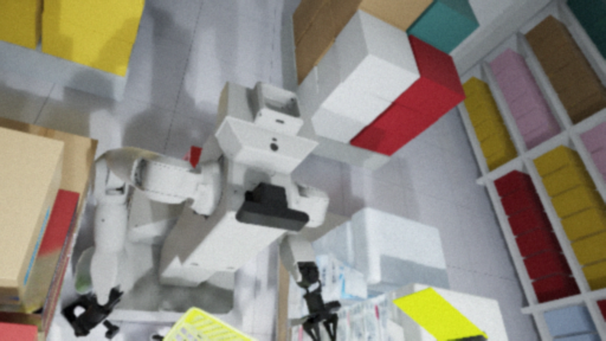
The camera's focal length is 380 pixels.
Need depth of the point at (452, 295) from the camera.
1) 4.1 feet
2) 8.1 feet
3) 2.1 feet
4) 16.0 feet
1) 4.1 feet
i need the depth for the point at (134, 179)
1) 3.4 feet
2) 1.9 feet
1) 3.4 feet
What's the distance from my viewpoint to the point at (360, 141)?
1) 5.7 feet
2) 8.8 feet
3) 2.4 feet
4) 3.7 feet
2) 8.8 feet
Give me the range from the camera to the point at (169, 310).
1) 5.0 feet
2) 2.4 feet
1) 5.0 feet
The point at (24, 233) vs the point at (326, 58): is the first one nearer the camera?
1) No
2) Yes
2) Yes
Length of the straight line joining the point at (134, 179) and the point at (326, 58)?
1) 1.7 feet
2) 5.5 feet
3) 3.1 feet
2) 5.5 feet
